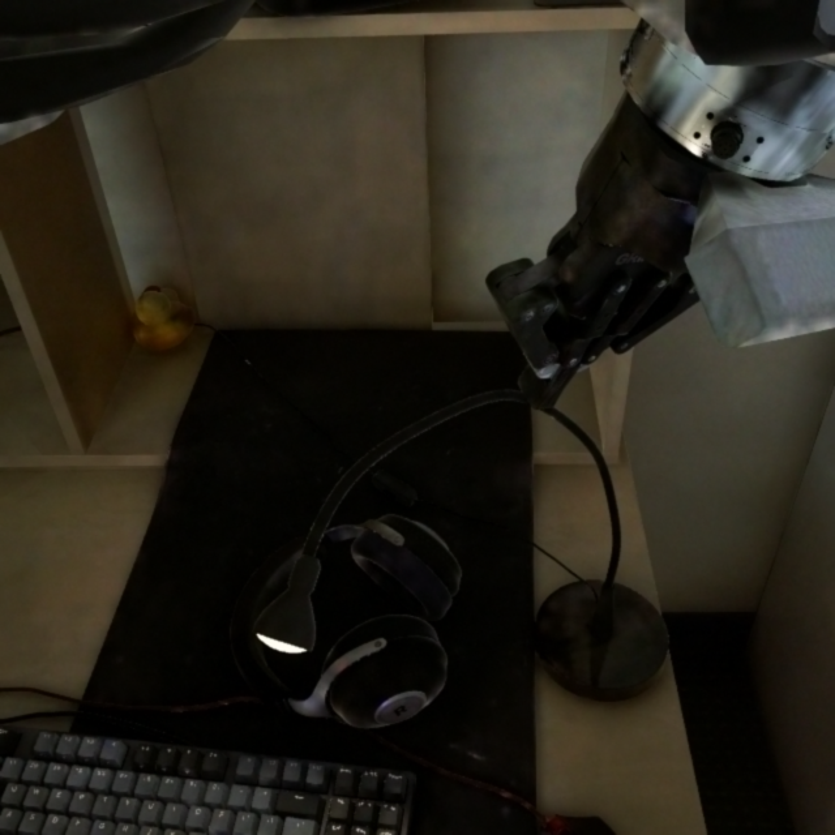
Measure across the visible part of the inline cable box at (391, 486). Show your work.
Physical size ≈ 5.0 cm
Opposite edges: (374, 476), (413, 500)
Size in pixels = sqrt((413 - 374)^2 + (500 - 476)^2) = 46 px
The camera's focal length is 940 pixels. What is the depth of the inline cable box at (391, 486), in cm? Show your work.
Distance = focal length * physical size / size in pixels = 940 * 5.0 / 46 = 102.2 cm
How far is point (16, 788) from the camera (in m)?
0.744
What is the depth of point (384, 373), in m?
1.138
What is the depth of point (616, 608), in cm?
86.8
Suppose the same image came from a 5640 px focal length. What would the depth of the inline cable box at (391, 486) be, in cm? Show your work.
Distance = focal length * physical size / size in pixels = 5640 * 5.0 / 46 = 613.0 cm
